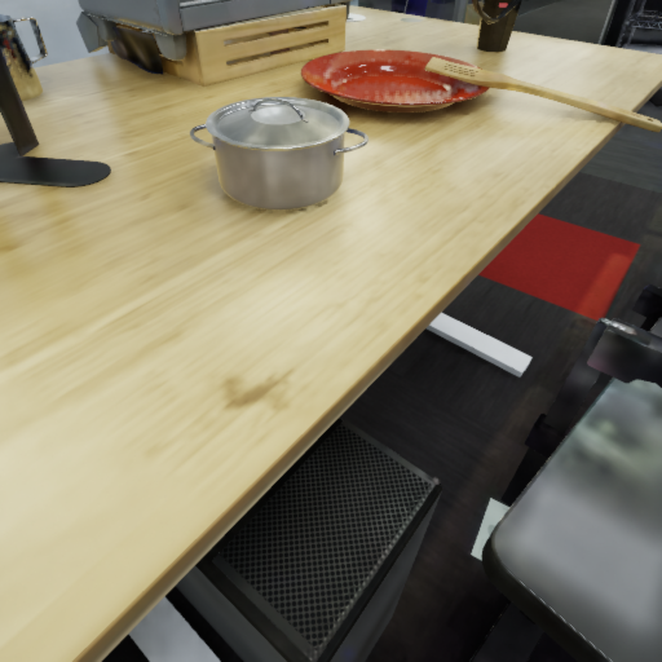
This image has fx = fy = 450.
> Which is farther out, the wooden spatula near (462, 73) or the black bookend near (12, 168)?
The wooden spatula.
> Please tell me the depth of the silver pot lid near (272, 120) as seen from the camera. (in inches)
15.4 inches.
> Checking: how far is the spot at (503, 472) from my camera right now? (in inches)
42.3 inches.
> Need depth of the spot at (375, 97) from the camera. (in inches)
23.8 inches.
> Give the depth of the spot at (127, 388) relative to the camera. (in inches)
9.7 inches.
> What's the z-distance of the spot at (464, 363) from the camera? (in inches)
52.4 inches.
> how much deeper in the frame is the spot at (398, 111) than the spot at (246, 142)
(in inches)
8.2 inches.
